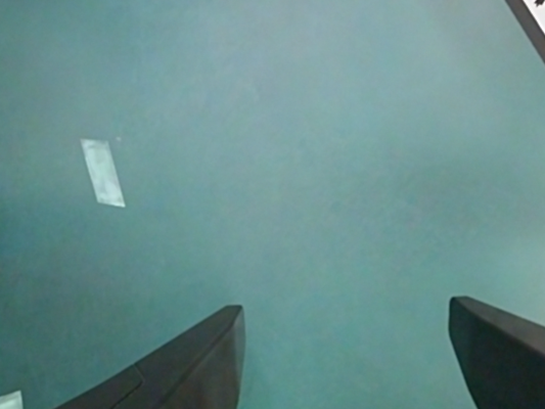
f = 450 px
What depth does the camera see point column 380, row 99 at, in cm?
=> 23.3 centimeters
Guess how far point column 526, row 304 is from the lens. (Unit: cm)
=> 19.7 centimeters
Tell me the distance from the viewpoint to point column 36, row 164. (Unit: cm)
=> 24.3 centimeters
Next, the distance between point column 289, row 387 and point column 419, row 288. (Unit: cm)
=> 7.3 centimeters
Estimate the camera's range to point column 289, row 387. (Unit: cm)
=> 19.9 centimeters
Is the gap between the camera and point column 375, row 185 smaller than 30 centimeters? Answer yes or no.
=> Yes
